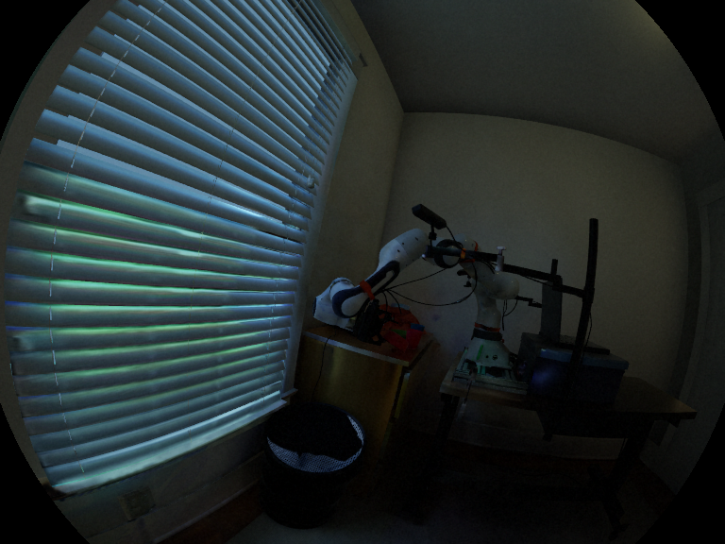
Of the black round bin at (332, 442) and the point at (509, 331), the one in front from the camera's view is the black round bin at (332, 442).
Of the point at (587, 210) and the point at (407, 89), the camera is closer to the point at (587, 210).
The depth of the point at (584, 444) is 1.17 m.
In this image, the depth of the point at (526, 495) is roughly 0.79 m.
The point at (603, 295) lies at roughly 1.29 m from the camera.
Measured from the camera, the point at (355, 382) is 1.02 m away.
